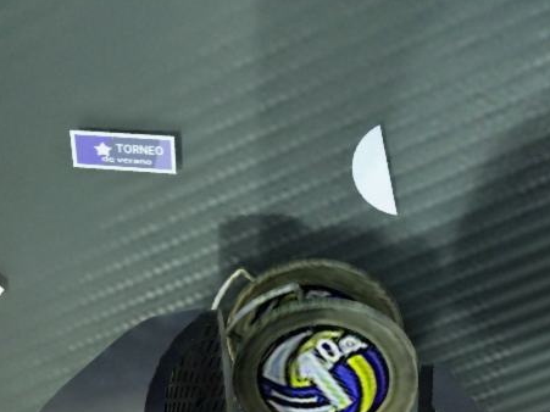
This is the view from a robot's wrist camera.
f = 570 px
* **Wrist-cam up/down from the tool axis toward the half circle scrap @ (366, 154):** up
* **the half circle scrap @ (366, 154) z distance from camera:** 11cm
